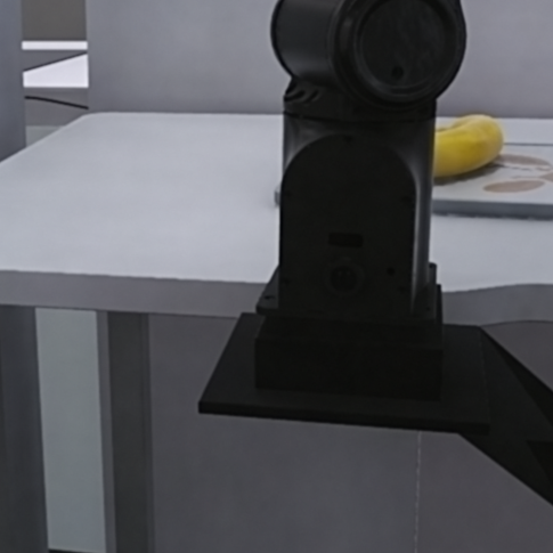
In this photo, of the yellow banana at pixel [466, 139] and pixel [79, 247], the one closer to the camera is pixel [79, 247].
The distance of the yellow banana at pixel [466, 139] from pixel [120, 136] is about 15.4 in.
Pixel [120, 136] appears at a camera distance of 43.8 in.
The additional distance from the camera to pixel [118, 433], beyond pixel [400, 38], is 32.4 in.
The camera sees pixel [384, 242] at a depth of 19.1 in.
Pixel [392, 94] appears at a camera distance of 18.8 in.
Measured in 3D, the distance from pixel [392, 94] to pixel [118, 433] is 35.1 in.
